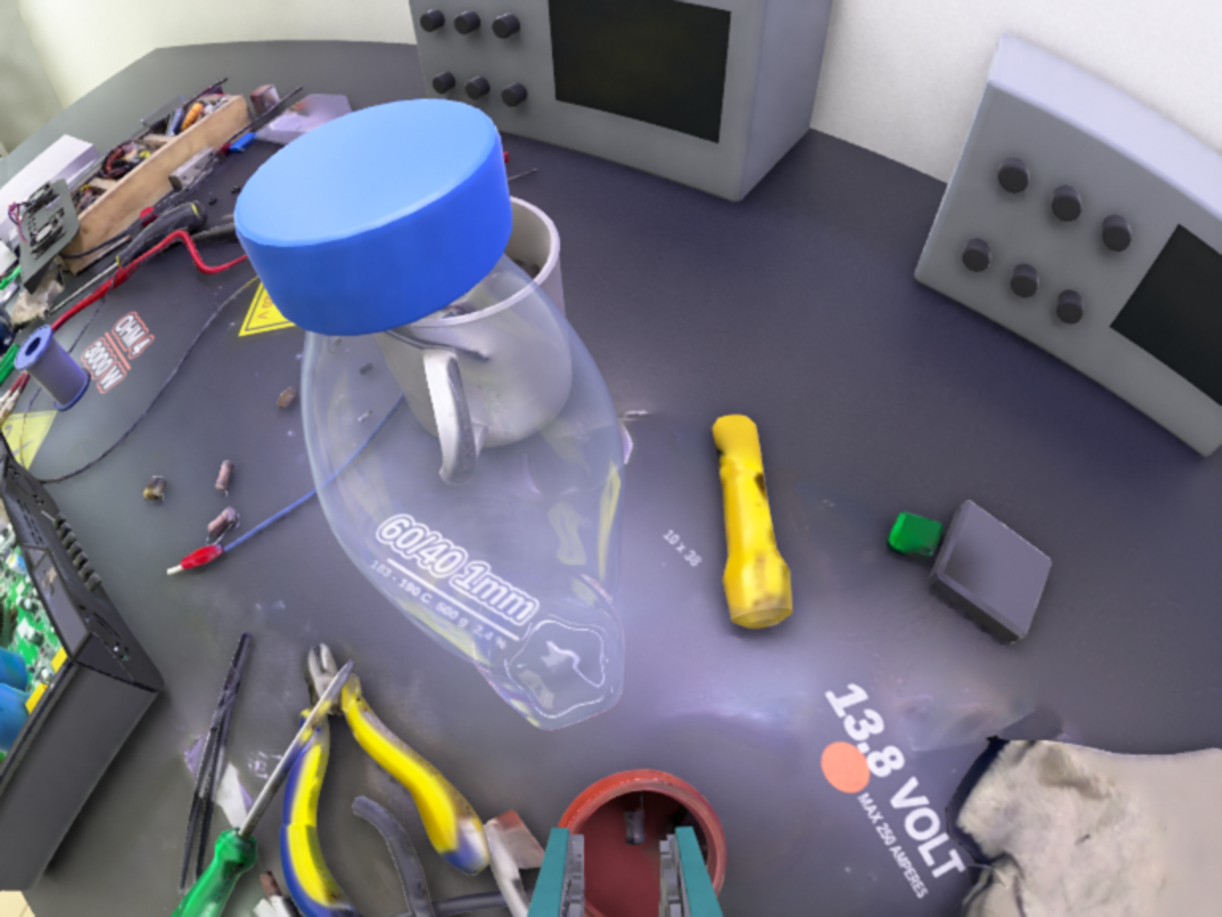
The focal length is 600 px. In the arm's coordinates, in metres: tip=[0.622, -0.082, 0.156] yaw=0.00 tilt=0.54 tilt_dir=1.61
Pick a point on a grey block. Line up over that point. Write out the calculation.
Grey block: pixel (990, 570)
Going straight down, the gripper lands at: (622, 846)
Gap right in the image ≈ 0.167 m
Gap up in the image ≈ 0.099 m
Image right, in the arm's axes = (cos(yaw), sin(yaw)) = (cos(0.00), sin(0.00)) = (1.000, 0.000)
Image up, in the arm's axes = (-sin(yaw), cos(yaw)) = (0.000, 1.000)
Move = gap right * image right + gap up * image up = 0.167 * (1.000, 0.000) + 0.099 * (0.000, 1.000) = (0.167, 0.099) m
Goal = tip + move = (0.622, -0.082) + (0.167, 0.099) = (0.789, 0.017) m
Distance to move = sqrt(0.167^2 + 0.099^2) = 0.194 m
Lined up before the move (within 0.02 m)? 0.194 >= 0.02, so no
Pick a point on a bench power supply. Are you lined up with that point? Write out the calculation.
Bench power supply: pixel (1125, 258)
Going straight down, the gripper lands at: (622, 846)
Gap right in the image ≈ 0.288 m
Gap up in the image ≈ 0.243 m
Image right, in the arm's axes = (cos(yaw), sin(yaw)) = (cos(0.00), sin(0.00)) = (1.000, 0.000)
Image up, in the arm's axes = (-sin(yaw), cos(yaw)) = (0.000, 1.000)
Move = gap right * image right + gap up * image up = 0.288 * (1.000, 0.000) + 0.243 * (0.000, 1.000) = (0.288, 0.243) m
Goal = tip + move = (0.622, -0.082) + (0.288, 0.243) = (0.910, 0.161) m
Distance to move = sqrt(0.288^2 + 0.243^2) = 0.377 m
Lined up (within 0.02 m)? 0.377 >= 0.02, so no
